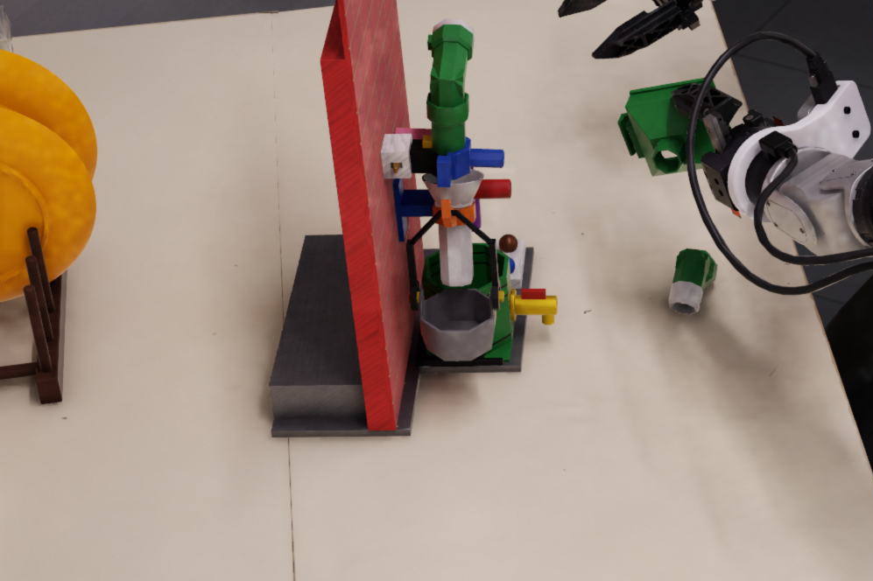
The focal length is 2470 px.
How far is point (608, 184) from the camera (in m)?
2.012
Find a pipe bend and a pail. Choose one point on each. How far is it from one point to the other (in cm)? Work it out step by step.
Pipe bend: pixel (444, 72), depth: about 167.5 cm
Pail: pixel (461, 321), depth: about 177.8 cm
Gap across the image: about 17.2 cm
Depth gap = 177.8 - 167.5 = 10.3 cm
Straight-line distance = sqrt(gap across the image^2 + depth gap^2) = sqrt(17.2^2 + 10.3^2) = 20.0 cm
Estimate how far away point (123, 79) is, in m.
2.197
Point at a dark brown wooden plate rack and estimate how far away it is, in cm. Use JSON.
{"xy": [47, 339], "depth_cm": 183.6}
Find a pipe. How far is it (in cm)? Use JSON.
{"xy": [441, 117], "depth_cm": 168.3}
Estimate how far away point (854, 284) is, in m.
3.196
